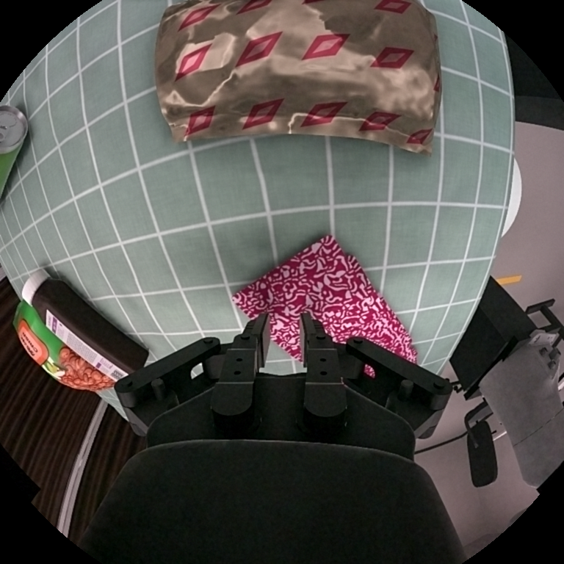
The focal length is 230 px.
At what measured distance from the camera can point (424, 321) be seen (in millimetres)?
187

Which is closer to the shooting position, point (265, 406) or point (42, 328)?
point (265, 406)

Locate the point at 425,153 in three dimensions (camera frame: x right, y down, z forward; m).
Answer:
(0.083, -0.074, 0.101)

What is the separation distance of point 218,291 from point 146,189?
0.091 metres

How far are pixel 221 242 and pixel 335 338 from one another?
4.79 inches

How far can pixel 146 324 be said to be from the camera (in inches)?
7.61

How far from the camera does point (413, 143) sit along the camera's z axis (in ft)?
0.315

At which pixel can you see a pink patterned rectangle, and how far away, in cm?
(327,293), 16.0 cm

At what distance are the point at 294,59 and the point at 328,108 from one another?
2.7 centimetres

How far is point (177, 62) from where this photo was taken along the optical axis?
0.205 ft

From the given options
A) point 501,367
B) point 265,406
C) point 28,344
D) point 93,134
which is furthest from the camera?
point 501,367

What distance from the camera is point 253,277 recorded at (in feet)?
0.532

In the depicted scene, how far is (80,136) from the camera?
0.095 m

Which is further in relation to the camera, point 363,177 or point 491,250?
point 491,250

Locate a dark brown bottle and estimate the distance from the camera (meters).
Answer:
[92, 334], 0.166 meters

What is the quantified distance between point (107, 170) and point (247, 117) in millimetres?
107

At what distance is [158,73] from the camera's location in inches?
2.68

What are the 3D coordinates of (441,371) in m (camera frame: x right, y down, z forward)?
(0.216, 0.121, 0.243)

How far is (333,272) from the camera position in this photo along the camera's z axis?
151 mm
